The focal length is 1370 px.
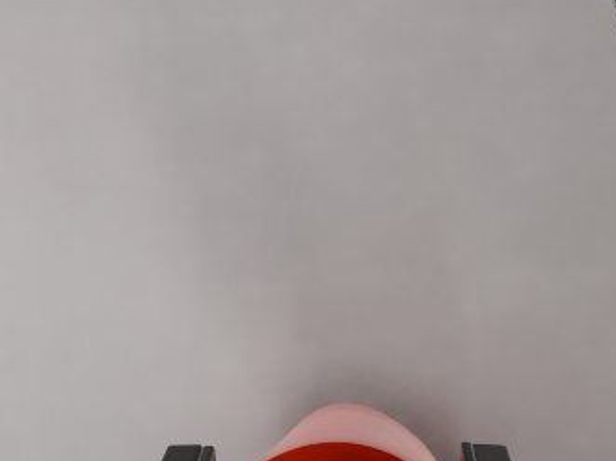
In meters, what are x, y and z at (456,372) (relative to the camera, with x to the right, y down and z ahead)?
(0.029, 0.027, 0.262)

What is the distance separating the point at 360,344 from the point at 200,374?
0.103 feet

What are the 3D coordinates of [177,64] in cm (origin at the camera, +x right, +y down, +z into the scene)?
(-2.5, -3.2, 26.7)

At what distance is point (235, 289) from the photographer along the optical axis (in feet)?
0.868

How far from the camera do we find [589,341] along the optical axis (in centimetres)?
26.1

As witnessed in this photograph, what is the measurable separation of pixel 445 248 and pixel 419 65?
36 mm

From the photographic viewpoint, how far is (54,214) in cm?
26.7

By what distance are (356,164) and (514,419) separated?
5.8 centimetres

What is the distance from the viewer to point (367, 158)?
264 mm

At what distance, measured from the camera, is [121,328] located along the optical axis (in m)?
0.265

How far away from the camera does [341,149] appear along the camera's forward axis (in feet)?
0.868

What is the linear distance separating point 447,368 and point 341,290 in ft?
0.083

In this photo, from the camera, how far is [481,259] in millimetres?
263

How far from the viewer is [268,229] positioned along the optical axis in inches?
10.42

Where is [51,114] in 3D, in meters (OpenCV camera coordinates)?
(-0.049, -0.022, 0.267)

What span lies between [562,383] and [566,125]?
0.164 feet

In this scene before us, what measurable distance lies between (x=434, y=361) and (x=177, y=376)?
5.0 centimetres

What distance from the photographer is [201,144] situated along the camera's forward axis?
0.266m
